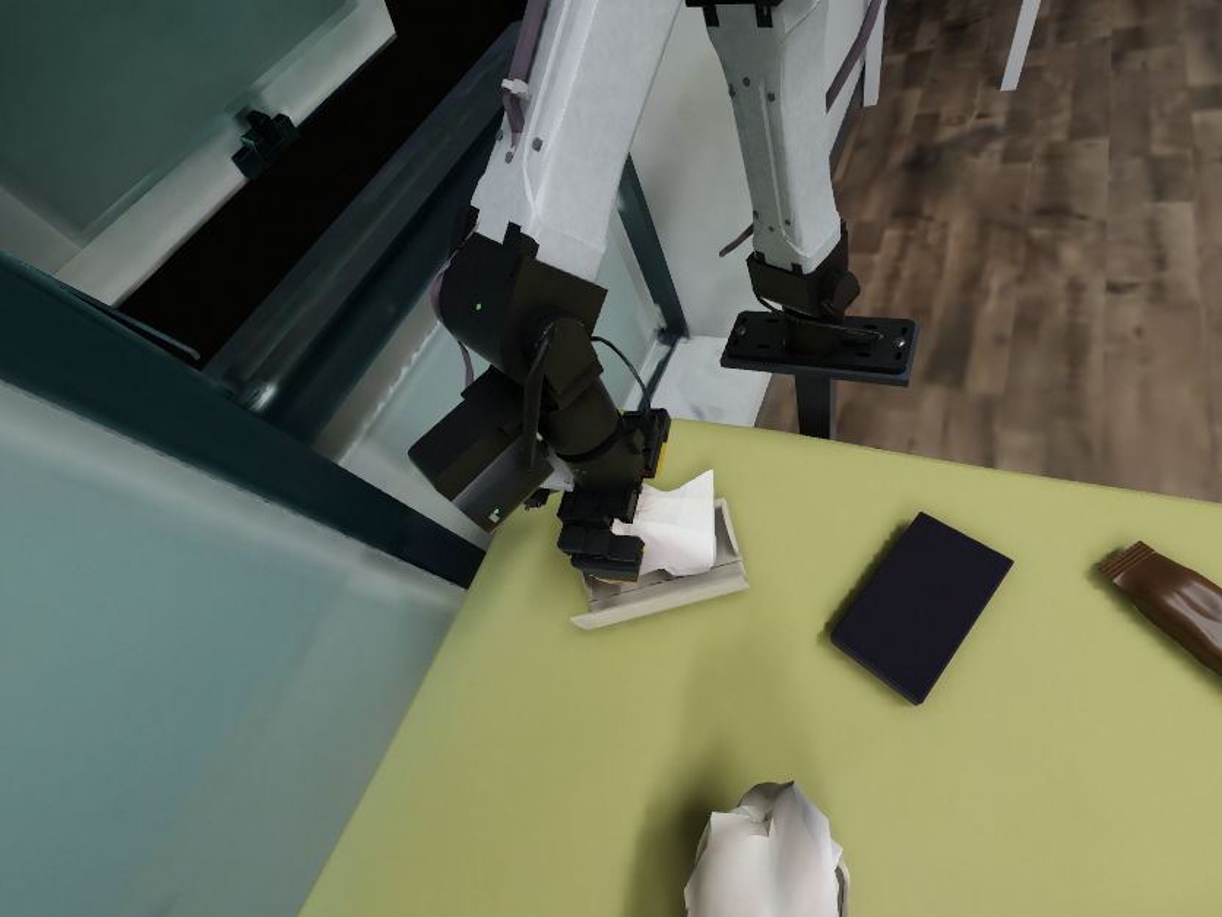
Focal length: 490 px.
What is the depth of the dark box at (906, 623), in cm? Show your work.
Real size ≈ 14.1 cm
Endpoints: (873, 673), (965, 535)
Apparent size = √((965 - 873)² + (673 - 535)²) = 166 px
Depth = focal length · real size / apparent size = 490 · 14.1 / 166 = 41.6 cm
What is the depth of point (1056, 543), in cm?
41.9
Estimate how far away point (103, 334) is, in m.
0.43
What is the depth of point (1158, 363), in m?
1.20
